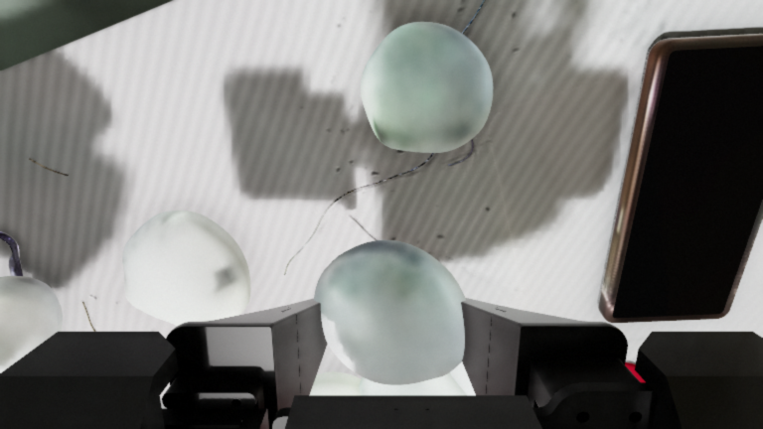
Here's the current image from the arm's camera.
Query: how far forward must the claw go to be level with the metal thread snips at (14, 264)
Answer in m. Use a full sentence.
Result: The forward offset of the metal thread snips at (14, 264) from the gripper's fingertips along the approach axis is 0.069 meters.
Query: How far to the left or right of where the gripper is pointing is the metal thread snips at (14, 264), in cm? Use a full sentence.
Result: Laterally, the metal thread snips at (14, 264) lies away from the gripper tips by 22.2 centimeters to the left.
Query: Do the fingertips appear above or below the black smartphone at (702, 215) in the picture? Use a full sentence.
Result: In the picture, the fingertips are below the black smartphone at (702, 215).
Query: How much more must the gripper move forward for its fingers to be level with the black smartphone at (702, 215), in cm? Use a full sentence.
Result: The gripper's remaining advance to be level with the black smartphone at (702, 215) is 5.8 centimeters.
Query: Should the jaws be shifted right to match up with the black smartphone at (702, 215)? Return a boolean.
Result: True
